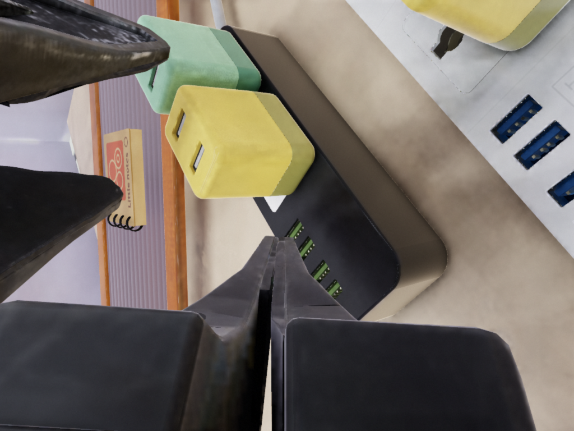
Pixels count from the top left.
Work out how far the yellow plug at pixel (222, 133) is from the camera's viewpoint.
14.4 centimeters

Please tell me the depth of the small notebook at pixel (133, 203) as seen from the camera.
32.6 centimeters

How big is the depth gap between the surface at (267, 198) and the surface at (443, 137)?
3.7 centimeters

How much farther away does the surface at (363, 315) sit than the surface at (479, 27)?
6.6 centimeters

